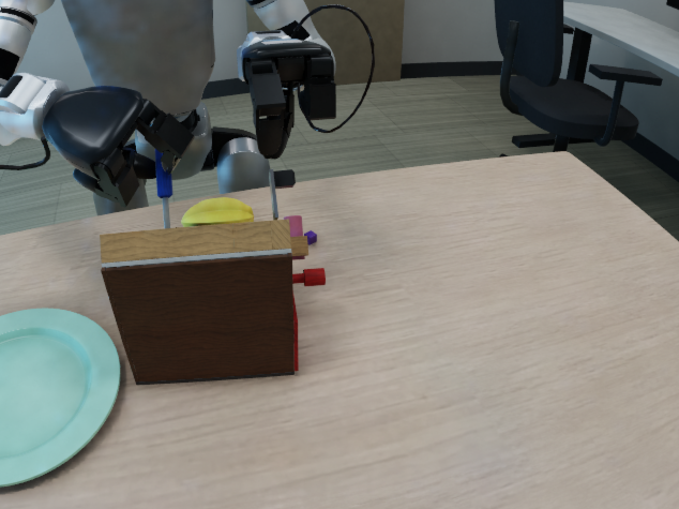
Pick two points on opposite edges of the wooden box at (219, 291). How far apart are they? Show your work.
Actual span ≈ 17.0 cm
Edges: (116, 323), (292, 269)
Span in pixels = sqrt((292 - 116)^2 + (323 - 269)^2) = 184 px
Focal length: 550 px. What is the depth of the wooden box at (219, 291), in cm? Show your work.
Distance from the camera = focal length * actual span / span in pixels = 550 * 17.0 / 184 = 50.8 cm
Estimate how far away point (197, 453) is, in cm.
48.4
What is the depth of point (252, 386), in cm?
54.6
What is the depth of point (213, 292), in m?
0.476
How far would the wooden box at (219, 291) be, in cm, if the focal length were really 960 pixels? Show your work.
Distance from the camera = focal length * actual span / span in pixels = 960 * 17.0 / 184 = 88.7 cm
